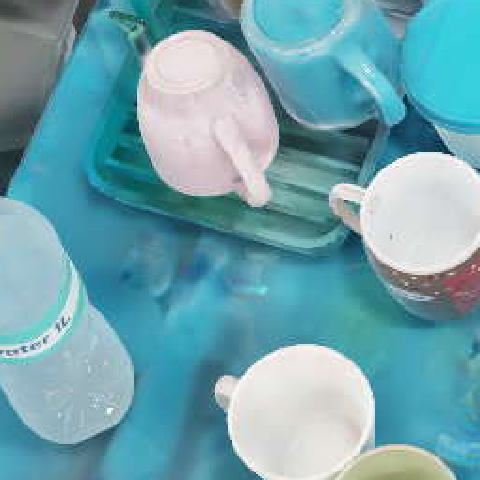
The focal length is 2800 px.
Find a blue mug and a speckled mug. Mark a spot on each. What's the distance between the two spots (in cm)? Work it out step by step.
Blue mug: pixel (322, 59), depth ≈ 169.9 cm
Speckled mug: pixel (430, 245), depth ≈ 179.8 cm
Offset across the image ≈ 13.2 cm
Depth offset = 179.8 - 169.9 = 9.9 cm
Distance = √(offset across the image² + depth offset²) = √(13.2² + 9.9²) = 16.5 cm
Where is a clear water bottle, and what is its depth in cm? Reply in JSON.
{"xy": [57, 381], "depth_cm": 169.0}
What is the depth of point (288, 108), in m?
1.765
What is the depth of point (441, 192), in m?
1.772
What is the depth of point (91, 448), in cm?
178.0
